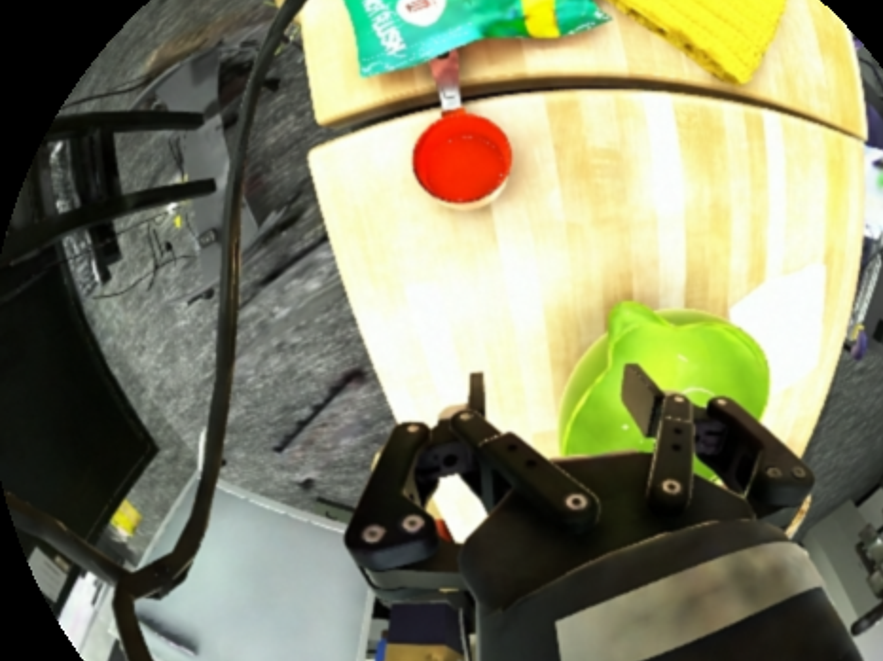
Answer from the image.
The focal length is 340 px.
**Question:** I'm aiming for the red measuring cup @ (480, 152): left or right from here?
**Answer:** Left.

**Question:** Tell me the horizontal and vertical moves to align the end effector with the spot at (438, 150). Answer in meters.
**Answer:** Left: 0.068 meters, up: 0.131 meters.

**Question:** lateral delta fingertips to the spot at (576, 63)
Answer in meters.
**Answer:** Right: 0.031 meters.

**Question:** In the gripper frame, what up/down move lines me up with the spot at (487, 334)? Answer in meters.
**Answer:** Down: 0.014 meters.

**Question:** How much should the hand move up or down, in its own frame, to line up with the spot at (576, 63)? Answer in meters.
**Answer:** Up: 0.207 meters.

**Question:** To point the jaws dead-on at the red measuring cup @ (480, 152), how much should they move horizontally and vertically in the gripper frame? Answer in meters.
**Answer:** Left: 0.039 meters, up: 0.128 meters.

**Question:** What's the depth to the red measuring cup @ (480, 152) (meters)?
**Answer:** Roughly 0.205 meters.

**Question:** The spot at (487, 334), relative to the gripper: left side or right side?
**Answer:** Left.

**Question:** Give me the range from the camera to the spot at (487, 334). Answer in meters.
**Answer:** Roughly 0.283 meters.

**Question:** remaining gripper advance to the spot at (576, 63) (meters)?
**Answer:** Roughly 0.090 meters.

